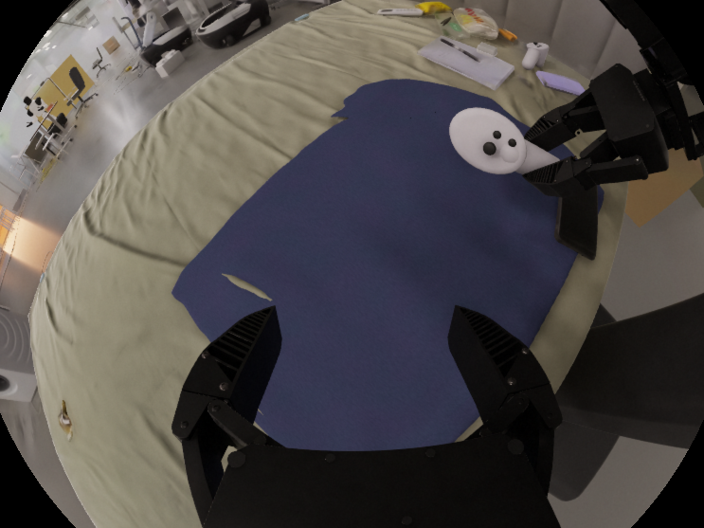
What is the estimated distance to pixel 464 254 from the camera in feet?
1.03

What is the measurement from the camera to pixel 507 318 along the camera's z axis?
0.28 m

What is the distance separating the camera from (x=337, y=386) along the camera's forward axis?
280mm

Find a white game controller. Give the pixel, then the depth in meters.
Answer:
(483, 136), 0.210 meters

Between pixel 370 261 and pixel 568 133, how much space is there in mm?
274

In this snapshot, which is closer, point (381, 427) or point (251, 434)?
point (251, 434)

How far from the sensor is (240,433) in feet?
0.22

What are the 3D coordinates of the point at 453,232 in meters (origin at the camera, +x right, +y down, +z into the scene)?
(0.132, -0.041, 0.326)

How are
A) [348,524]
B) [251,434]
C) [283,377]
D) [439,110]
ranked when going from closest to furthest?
[348,524]
[251,434]
[283,377]
[439,110]

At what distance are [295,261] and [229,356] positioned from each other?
0.810 ft

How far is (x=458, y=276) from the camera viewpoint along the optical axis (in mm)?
307

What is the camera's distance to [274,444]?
6.4cm

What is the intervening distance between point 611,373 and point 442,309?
307 millimetres

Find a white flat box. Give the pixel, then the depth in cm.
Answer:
(496, 70), 43.0 cm

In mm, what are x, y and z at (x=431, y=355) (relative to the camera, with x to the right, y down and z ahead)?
(90, 103, 279)

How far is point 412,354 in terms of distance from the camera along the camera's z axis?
28.3 cm

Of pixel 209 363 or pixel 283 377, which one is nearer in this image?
pixel 209 363

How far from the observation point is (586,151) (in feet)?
0.47

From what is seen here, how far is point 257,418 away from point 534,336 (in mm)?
358

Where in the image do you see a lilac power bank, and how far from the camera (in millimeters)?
[568,82], 408 millimeters
